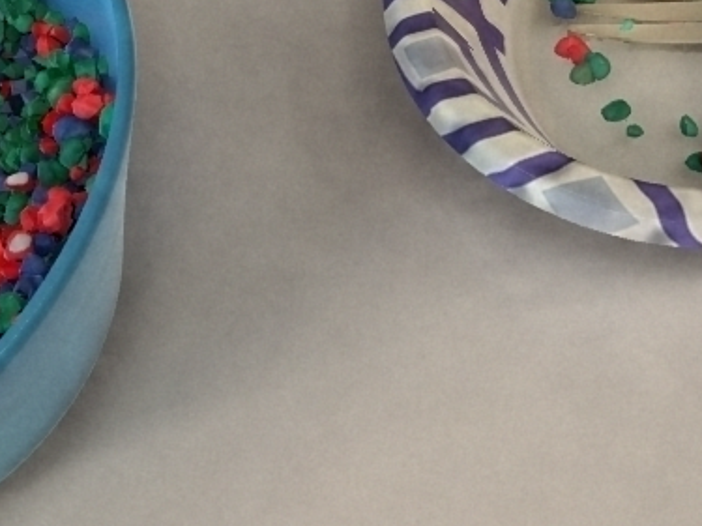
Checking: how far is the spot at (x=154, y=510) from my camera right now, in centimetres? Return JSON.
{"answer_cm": 30.5}
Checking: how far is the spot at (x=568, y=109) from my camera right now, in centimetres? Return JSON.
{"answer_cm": 32.8}
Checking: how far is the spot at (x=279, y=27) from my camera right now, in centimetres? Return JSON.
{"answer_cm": 36.5}
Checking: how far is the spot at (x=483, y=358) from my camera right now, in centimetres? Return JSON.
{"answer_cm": 30.3}
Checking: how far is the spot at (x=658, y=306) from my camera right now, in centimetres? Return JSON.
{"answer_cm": 29.9}
